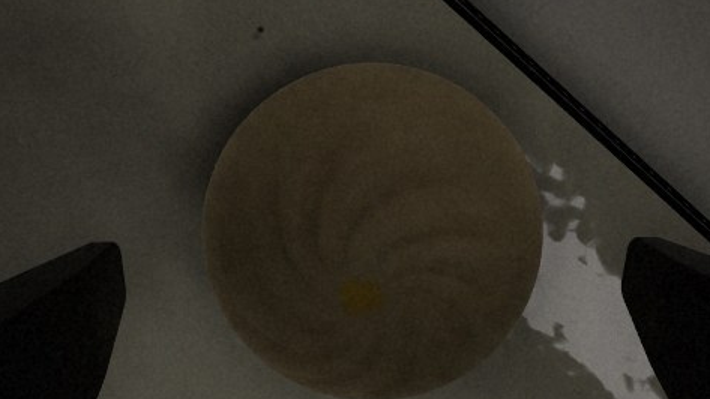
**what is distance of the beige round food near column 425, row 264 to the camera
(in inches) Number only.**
4.0

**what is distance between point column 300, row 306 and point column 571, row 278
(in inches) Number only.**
2.6

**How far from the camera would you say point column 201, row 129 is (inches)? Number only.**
5.4

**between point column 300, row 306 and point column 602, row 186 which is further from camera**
point column 602, row 186

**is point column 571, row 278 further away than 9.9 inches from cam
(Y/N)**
N

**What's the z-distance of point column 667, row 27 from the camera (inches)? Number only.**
5.7

